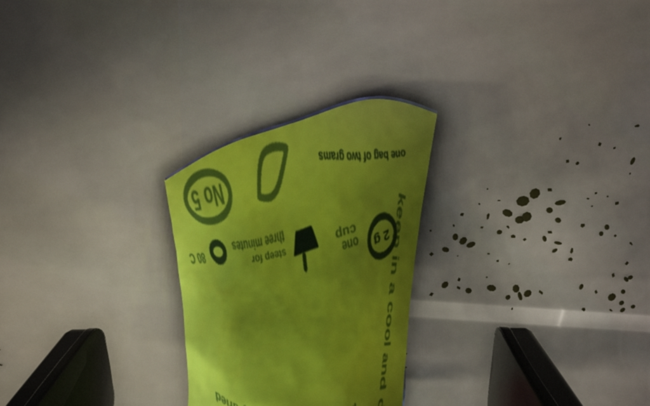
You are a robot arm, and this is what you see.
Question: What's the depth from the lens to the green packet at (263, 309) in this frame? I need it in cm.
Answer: 10.5 cm or so.

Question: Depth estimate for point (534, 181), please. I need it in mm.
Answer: 114 mm from the camera.

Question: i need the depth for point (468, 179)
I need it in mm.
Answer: Close to 114 mm.

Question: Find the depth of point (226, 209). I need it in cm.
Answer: Looks like 10.7 cm.

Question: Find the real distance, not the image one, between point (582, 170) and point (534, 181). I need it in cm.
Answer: 1.1 cm or so.

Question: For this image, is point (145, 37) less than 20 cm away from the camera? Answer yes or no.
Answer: Yes

